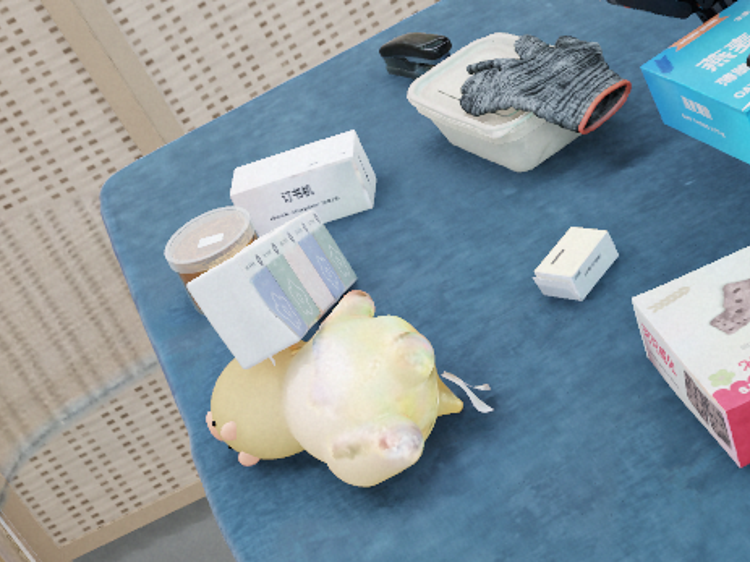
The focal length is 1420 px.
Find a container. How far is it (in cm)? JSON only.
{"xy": [524, 141], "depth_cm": 126.9}
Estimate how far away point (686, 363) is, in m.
0.935
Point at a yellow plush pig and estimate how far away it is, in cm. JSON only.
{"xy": [371, 368], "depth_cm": 99.1}
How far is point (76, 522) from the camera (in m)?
2.291
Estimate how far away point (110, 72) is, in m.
1.905
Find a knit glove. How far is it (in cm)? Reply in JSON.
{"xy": [587, 94], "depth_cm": 122.6}
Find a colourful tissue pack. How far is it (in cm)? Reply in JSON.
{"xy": [256, 313], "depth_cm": 100.3}
